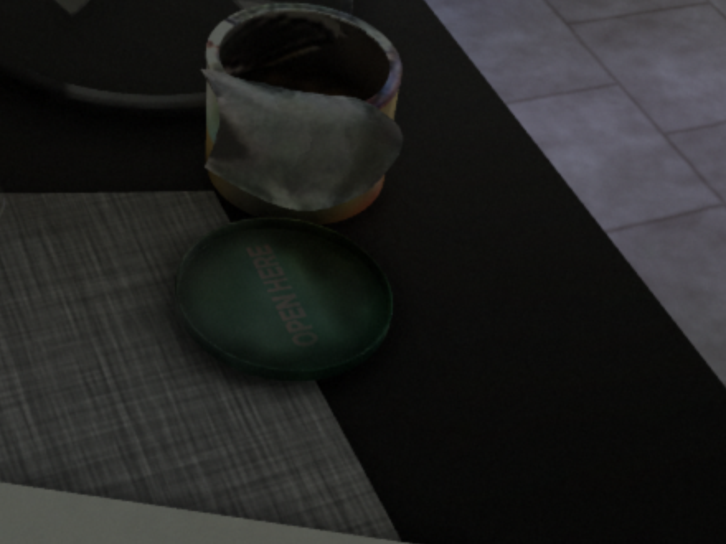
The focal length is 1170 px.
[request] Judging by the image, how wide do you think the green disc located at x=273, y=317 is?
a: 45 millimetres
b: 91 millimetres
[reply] b: 91 millimetres
